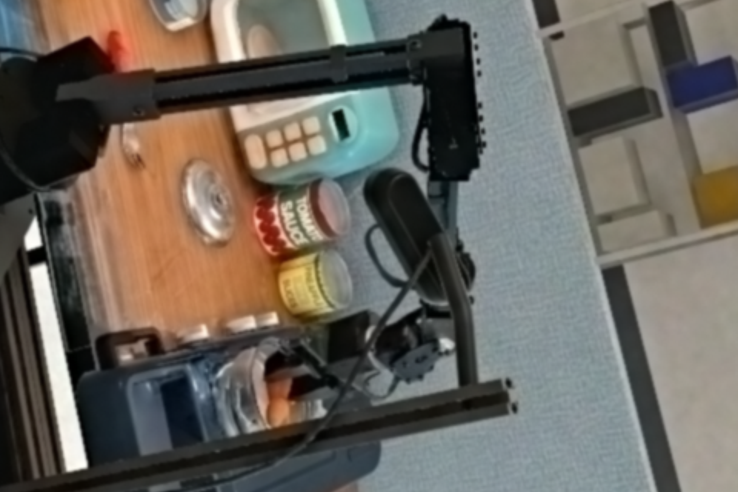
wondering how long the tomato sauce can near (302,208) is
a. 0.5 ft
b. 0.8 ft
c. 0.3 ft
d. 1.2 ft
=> c
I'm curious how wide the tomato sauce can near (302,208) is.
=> 0.2 ft
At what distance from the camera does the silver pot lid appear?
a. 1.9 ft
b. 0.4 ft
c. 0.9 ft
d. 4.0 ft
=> d
